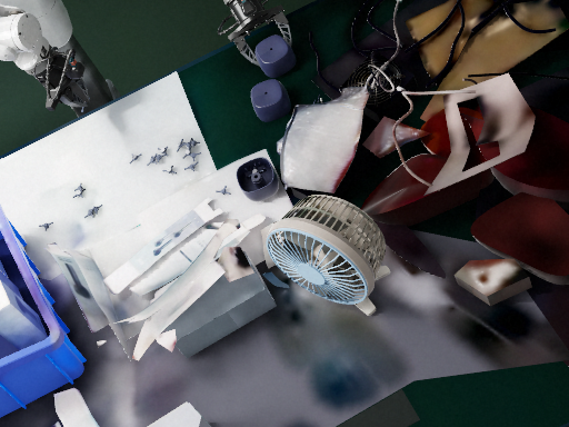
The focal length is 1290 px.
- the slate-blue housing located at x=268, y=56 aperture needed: 0.08 metres
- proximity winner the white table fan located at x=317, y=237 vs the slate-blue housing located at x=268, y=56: the white table fan
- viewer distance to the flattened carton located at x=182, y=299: 2.72 metres
